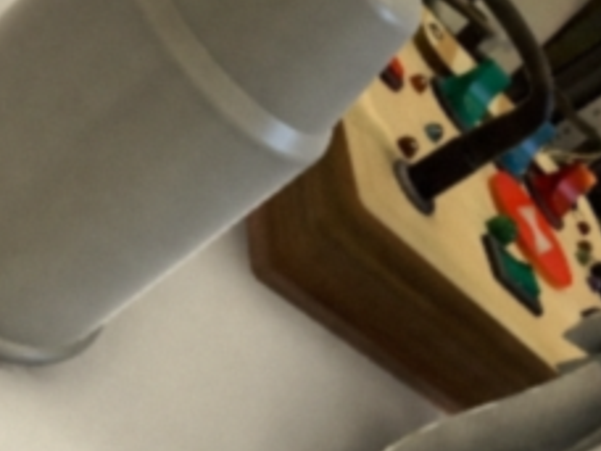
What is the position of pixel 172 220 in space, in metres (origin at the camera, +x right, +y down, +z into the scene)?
(-0.016, -0.001, 0.110)

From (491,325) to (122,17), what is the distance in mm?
141

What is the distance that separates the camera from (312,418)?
0.19 m

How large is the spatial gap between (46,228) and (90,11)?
0.03 meters

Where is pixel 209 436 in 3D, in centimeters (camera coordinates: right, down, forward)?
(-1.6, 3.6, 15.5)

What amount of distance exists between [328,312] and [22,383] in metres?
0.09

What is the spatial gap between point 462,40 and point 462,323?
4.583ft

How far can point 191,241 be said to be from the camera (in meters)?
0.12

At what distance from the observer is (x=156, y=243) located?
113mm

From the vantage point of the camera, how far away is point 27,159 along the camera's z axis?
10.5 cm

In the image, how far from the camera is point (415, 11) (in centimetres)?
10.7

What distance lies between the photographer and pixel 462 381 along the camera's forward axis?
0.758 feet

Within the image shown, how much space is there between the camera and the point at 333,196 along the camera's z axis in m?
0.19

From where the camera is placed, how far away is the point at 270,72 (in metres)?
0.10

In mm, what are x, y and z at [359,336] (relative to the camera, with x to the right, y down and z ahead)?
(14, 26, 215)

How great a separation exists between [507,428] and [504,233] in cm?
8.6

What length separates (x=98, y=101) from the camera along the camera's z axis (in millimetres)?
101
